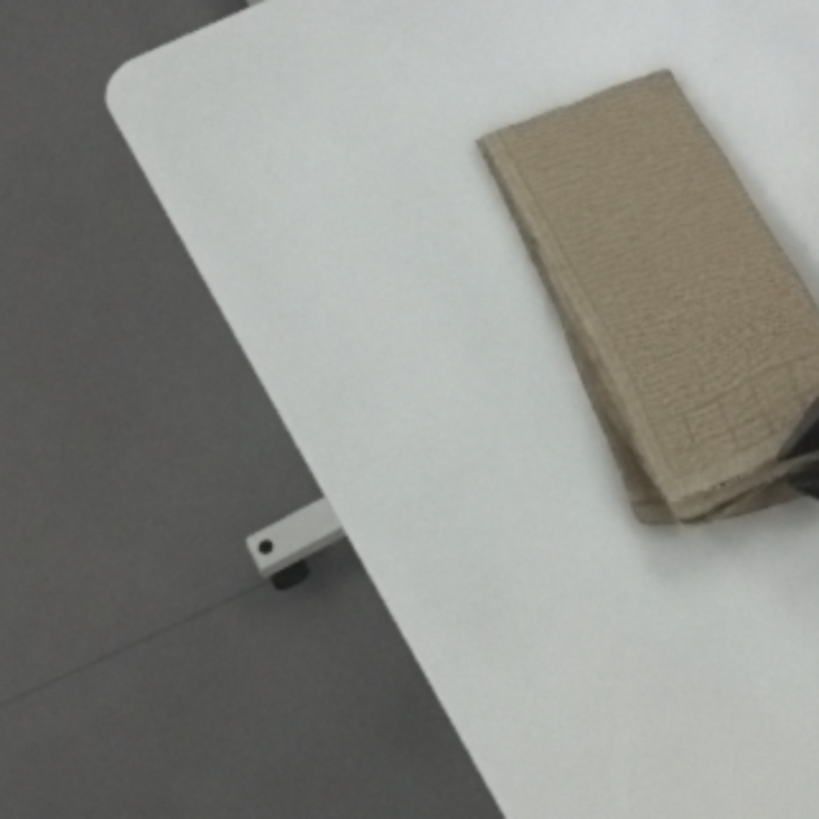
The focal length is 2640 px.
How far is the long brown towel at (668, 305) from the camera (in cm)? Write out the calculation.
True size ≈ 17.7 cm
Edges: (569, 347), (785, 256)
Size in pixels = sqrt((785 - 569)^2 + (347 - 256)^2) = 234 px
Depth = focal length * true size / size in pixels = 2640 * 17.7 / 234 = 199.7 cm
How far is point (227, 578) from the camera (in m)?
2.82
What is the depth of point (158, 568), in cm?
283.6
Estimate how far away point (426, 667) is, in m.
1.90
